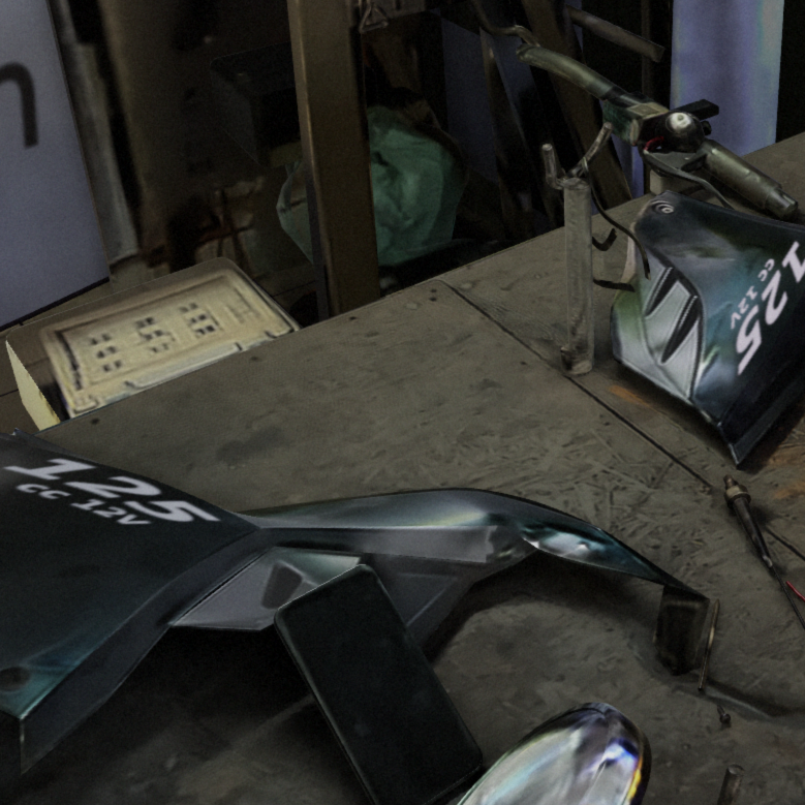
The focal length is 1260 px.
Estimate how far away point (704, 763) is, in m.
0.805
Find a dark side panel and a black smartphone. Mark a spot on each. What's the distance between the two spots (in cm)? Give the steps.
Dark side panel: pixel (37, 620), depth ≈ 83.2 cm
Black smartphone: pixel (331, 621), depth ≈ 82.4 cm
Offset in the image plane ≈ 19.5 cm
Depth offset = 83.2 - 82.4 = 0.8 cm
Straight-line distance = sqrt(offset in the image plane^2 + depth offset^2) = sqrt(19.5^2 + 0.8^2) = 19.5 cm
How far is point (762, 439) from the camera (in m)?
1.075
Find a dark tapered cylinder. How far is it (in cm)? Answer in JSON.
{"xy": [734, 492], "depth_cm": 99.5}
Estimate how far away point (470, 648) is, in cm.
89.3
